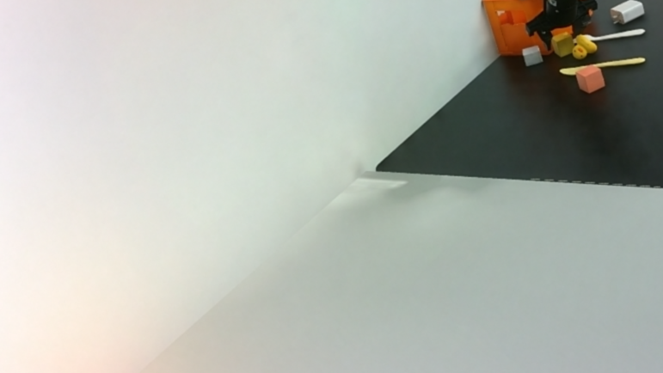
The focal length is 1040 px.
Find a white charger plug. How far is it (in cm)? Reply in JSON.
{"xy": [633, 9], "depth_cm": 210.8}
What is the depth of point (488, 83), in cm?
206.1
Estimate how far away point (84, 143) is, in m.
1.421
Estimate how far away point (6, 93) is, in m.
1.332
